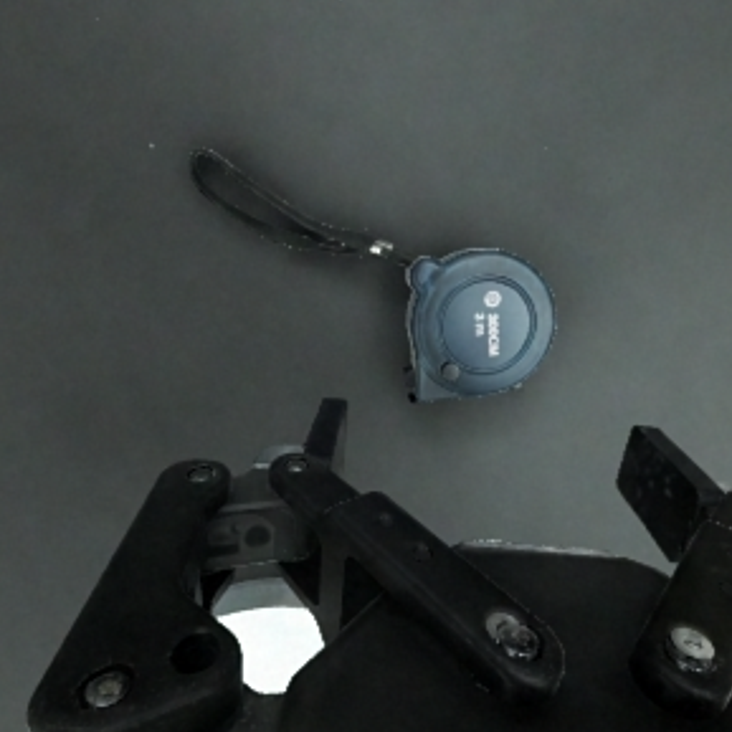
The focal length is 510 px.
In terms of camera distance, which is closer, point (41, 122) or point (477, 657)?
point (477, 657)

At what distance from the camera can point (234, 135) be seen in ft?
0.72

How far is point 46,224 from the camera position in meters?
0.22

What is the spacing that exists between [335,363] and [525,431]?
4.04 inches

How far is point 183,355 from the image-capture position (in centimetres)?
23.4

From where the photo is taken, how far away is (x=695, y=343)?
0.830 ft

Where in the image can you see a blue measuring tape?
[472, 350]

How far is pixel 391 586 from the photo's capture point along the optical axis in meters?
0.08

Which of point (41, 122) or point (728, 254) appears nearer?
point (41, 122)

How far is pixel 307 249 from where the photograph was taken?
0.22m

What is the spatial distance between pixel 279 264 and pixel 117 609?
6.93 inches

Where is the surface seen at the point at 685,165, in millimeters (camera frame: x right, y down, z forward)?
(147, -87, 235)

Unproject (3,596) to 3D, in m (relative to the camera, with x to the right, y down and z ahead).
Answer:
(-0.176, 0.117, 0.251)

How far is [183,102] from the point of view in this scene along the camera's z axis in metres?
0.21

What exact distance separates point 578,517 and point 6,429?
28.5cm

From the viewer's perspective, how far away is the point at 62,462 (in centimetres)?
24.0

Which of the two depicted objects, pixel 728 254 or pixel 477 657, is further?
pixel 728 254

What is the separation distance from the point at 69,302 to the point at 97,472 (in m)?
0.08
